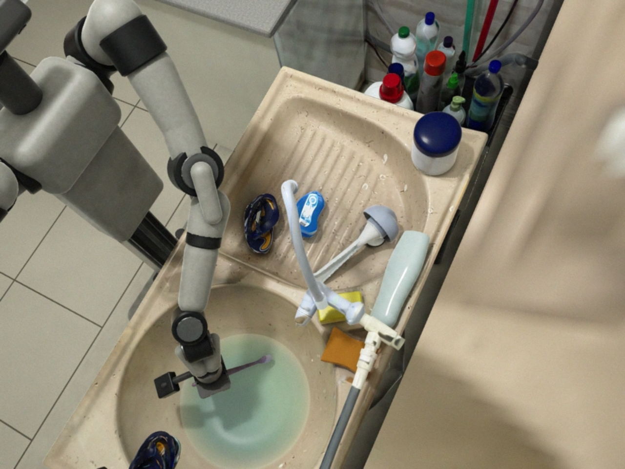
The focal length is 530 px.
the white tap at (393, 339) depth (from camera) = 94.0 cm
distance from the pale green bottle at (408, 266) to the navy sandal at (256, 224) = 35.7 cm
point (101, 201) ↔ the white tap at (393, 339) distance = 61.5 cm
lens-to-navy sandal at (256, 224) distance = 118.9 cm
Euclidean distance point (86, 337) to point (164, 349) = 106.9 cm
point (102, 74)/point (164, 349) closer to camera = point (102, 74)
